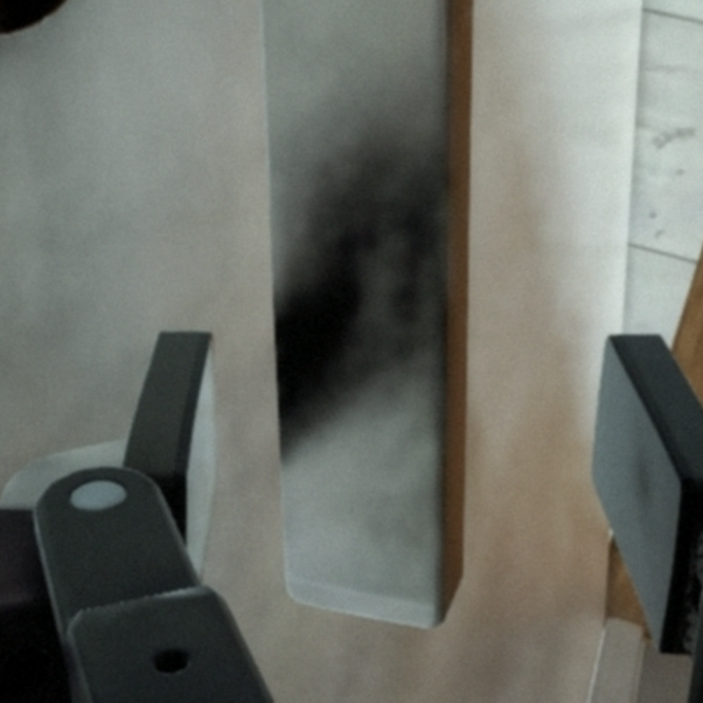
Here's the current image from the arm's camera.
(1) hmm, the point at (4, 313)... left of my hand or right? Answer in a sentence.
Solution: I'd say left.
(2) Sighting down the gripper, is the point at (13, 438) within 3 cm of that line? (yes/no)
Solution: no
(3) Straight-line distance, gripper fingertips to the point at (501, 306), in centimetres? Tell me briefly.
Solution: 37.8 cm from the fingertips.
(4) How far forward is the point at (13, 438), measured from the fingertips along where the gripper points, in centimetres? Tell me briefly.
Solution: Close to 0.9 cm.
(5) how far is the point at (4, 313) in front of gripper along the direction its pointing
(Unit: centimetres) Answer in a sentence.
Solution: The point at (4, 313) is 1.1 cm ahead.
